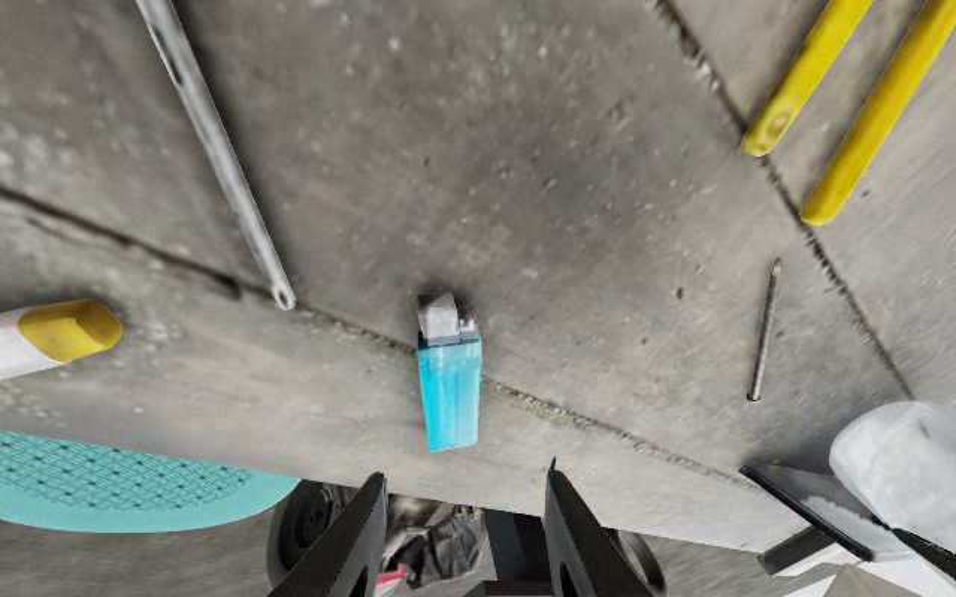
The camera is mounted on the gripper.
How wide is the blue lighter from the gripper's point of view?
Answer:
23 mm
